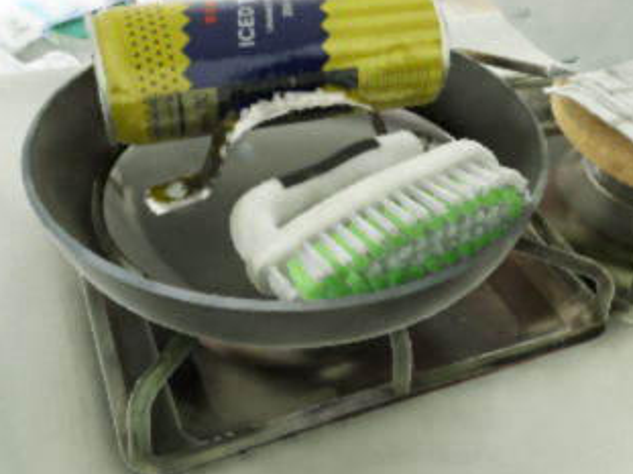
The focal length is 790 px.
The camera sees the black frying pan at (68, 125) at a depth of 0.342 m.
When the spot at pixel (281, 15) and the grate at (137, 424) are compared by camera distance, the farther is the spot at pixel (281, 15).
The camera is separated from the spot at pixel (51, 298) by 0.364 m.
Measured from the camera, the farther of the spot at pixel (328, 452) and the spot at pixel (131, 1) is the spot at pixel (131, 1).
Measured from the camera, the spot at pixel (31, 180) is 0.292 m away.
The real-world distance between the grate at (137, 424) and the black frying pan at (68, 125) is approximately 0.134 m.
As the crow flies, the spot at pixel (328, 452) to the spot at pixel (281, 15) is 0.173 m.
